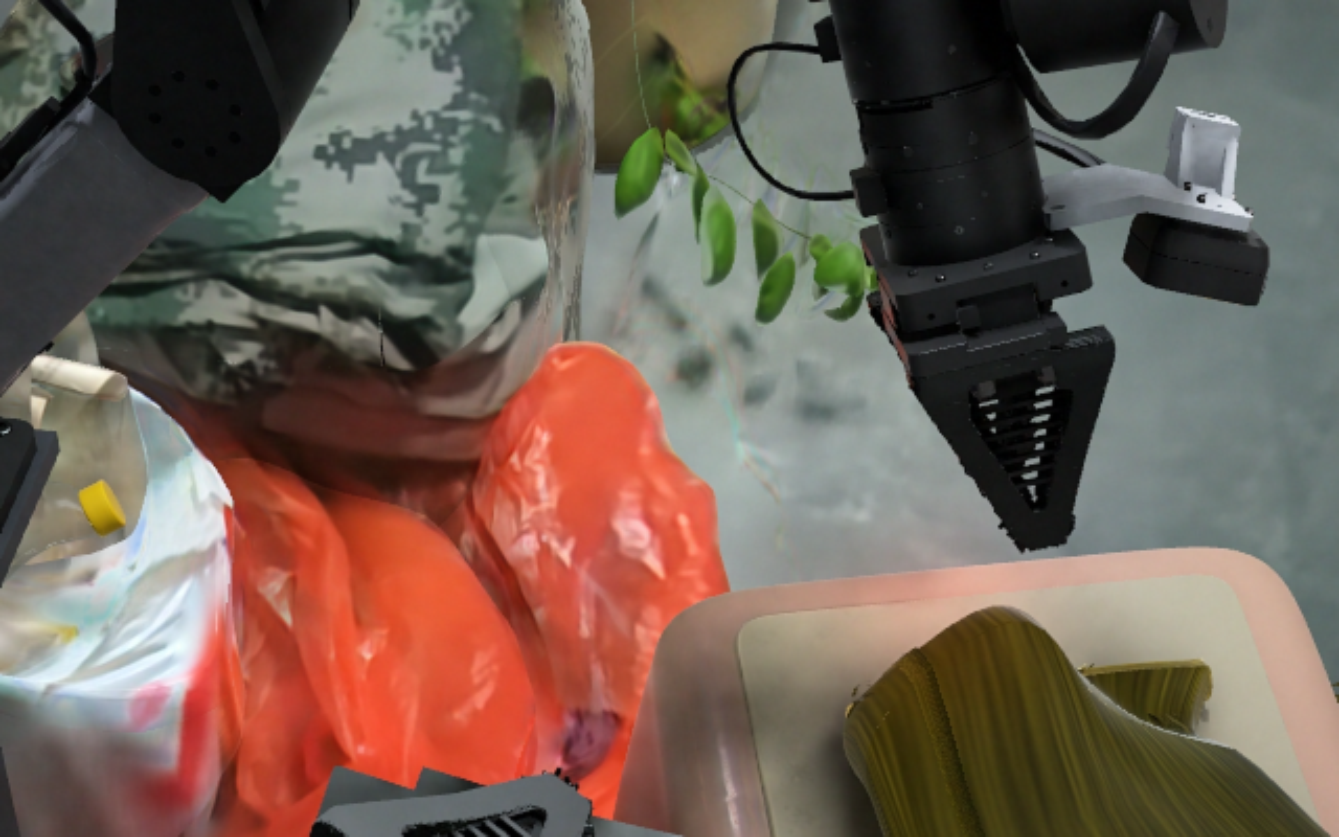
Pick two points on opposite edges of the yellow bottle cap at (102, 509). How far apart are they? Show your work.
Physical size ≈ 2.5 cm
Edges: (90, 485), (113, 531)
Size in pixels = sqrt((113 - 90)^2 + (531 - 485)^2) = 51 px
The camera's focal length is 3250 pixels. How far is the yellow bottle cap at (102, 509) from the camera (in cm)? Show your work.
Depth = focal length * physical size / size in pixels = 3250 * 2.5 / 51 = 159.3 cm
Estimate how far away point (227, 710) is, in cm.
166.6
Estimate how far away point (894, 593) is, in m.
1.298
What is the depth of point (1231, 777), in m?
1.148
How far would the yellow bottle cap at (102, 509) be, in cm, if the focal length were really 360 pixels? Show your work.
Depth = focal length * physical size / size in pixels = 360 * 2.5 / 51 = 17.6 cm
